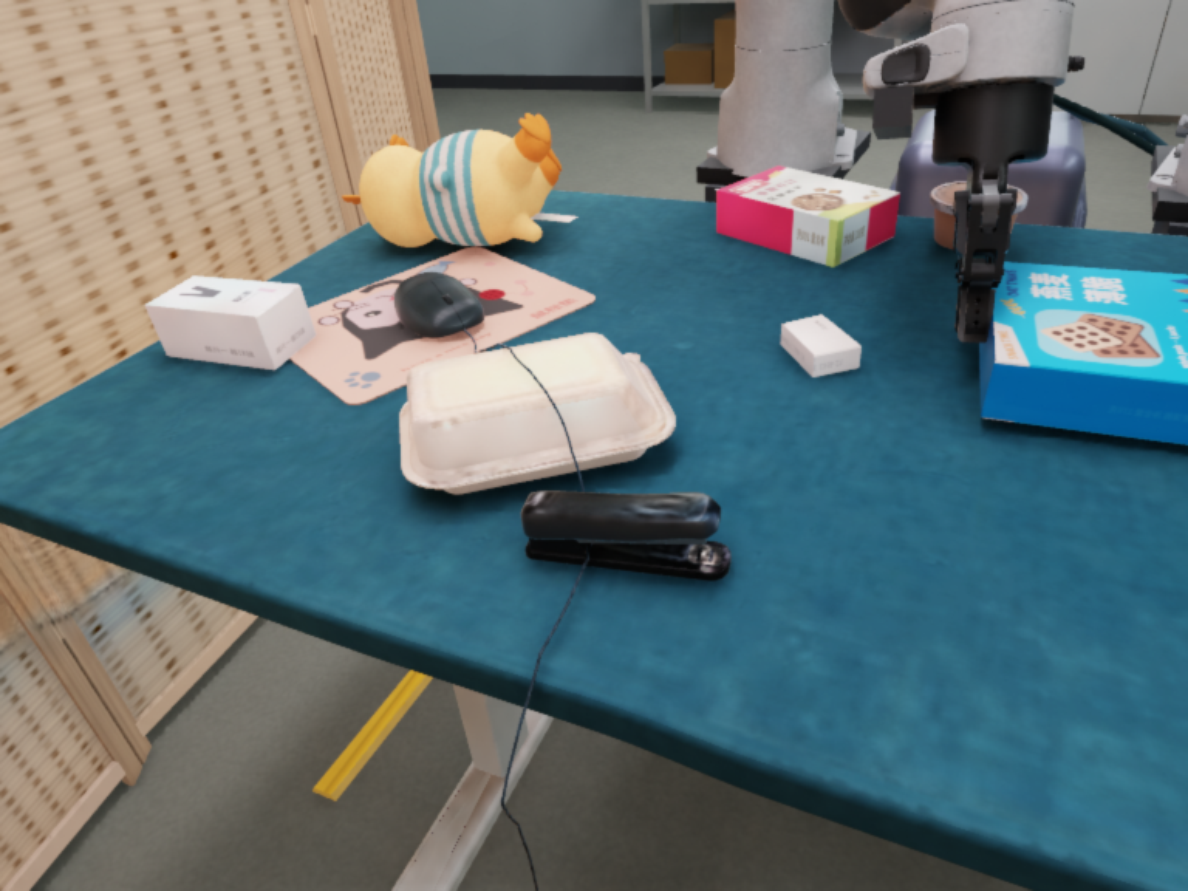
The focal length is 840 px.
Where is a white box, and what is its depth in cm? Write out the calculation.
Position in the image: (248, 320)
Opposite edges: (150, 316), (313, 329)
Span in the image = √((313 − 150)² + (329 − 316)²) = 164 px
Real span ≈ 14.0 cm
Depth = focal length × real span / span in the image = 840 × 14.0 / 164 = 71.7 cm
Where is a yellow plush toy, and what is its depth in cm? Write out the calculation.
Position in the image: (409, 201)
Opposite edges: (362, 204), (559, 172)
Span in the image = √((559 − 362)² + (204 − 172)²) = 200 px
Real span ≈ 21.5 cm
Depth = focal length × real span / span in the image = 840 × 21.5 / 200 = 90.3 cm
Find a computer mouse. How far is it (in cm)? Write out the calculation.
Position in the image: (430, 297)
Opposite edges: (396, 314), (473, 294)
Span in the image = √((473 − 396)² + (314 − 294)²) = 80 px
Real span ≈ 7.5 cm
Depth = focal length × real span / span in the image = 840 × 7.5 / 80 = 78.8 cm
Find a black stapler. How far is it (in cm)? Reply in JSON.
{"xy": [678, 528], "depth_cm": 44.9}
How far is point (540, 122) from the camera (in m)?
0.831
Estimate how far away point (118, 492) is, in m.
0.594
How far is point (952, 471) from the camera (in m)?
0.541
